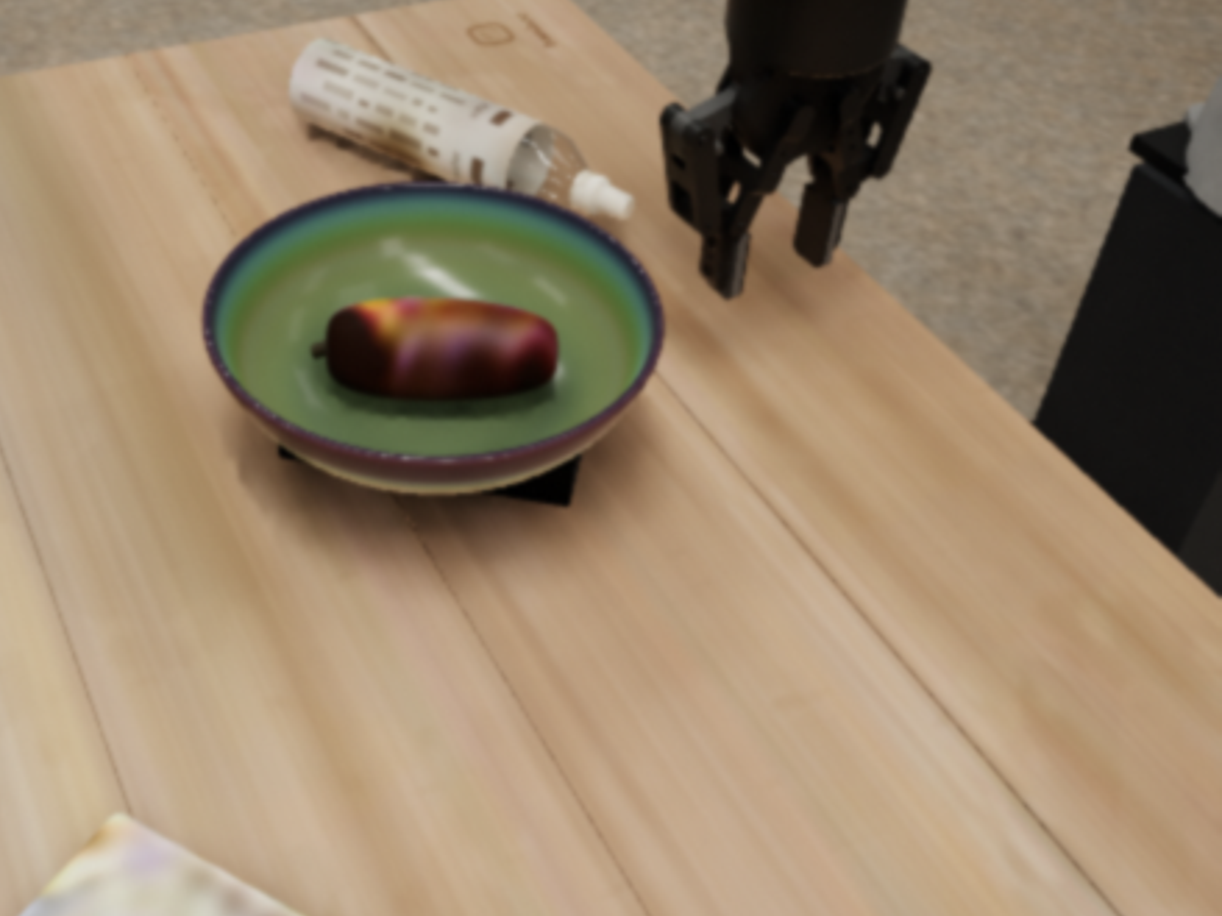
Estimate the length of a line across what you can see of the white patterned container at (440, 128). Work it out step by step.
Actual span ≈ 4.7 cm
Opposite edges: (425, 169), (456, 89)
Span in the image = √((456 - 425)² + (169 - 89)²) = 86 px
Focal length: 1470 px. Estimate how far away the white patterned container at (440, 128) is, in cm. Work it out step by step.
Distance from the camera = focal length × actual span / span in the image = 1470 × 4.7 / 86 = 80.3 cm
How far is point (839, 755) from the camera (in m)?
0.571
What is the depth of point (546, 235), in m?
0.697
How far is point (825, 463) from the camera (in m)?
0.692
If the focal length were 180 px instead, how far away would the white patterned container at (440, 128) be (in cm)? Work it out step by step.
Distance from the camera = focal length × actual span / span in the image = 180 × 4.7 / 86 = 9.8 cm
